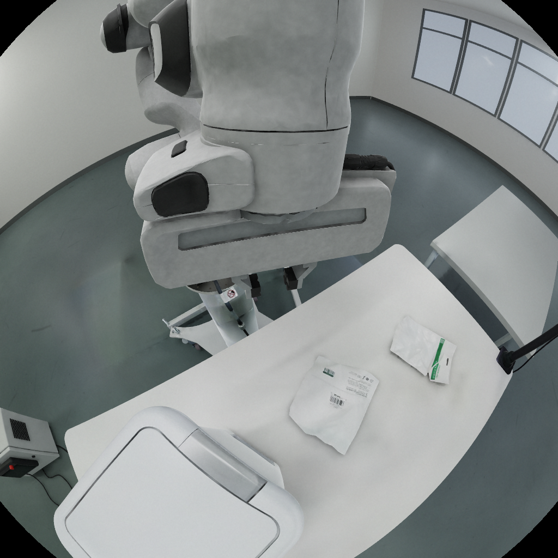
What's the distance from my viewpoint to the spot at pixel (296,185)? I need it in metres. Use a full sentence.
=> The spot at pixel (296,185) is at a depth of 0.116 m.
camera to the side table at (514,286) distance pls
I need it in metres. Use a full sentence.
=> From where the picture was taken, the side table at (514,286) is about 0.652 m away.
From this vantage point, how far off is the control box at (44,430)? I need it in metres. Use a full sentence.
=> The control box at (44,430) lies at roughly 0.824 m from the camera.
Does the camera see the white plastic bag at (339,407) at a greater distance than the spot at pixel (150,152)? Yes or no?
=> yes
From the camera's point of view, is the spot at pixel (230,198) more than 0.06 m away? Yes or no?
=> yes
